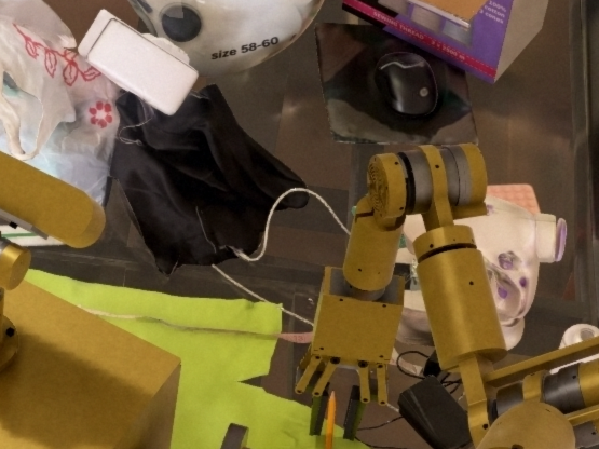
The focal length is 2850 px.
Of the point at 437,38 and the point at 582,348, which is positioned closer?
the point at 582,348

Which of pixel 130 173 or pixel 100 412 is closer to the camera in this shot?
pixel 100 412

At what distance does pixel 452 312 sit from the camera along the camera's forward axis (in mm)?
2720

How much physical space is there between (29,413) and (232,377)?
0.798 metres

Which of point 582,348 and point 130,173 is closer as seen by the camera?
point 582,348

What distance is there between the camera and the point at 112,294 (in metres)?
3.183

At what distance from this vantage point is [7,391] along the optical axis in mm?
2356

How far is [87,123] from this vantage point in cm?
324.4

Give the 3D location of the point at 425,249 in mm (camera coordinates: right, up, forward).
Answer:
(122, -24, 2752)

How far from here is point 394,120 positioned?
3.424 metres

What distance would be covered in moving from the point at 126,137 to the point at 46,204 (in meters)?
0.947

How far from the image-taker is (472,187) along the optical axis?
2.780 m

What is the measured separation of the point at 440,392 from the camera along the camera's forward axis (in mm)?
3108

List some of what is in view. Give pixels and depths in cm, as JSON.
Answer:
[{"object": "black computer mouse", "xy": [391, 76], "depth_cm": 343.4}, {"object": "white rectangular block", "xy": [152, 62], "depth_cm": 320.1}]

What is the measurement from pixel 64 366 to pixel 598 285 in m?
1.055

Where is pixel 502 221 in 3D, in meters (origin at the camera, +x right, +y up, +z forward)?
(0.218, 0.003, 3.077)

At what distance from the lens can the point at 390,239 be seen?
9.215ft

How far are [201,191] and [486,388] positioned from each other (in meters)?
0.644
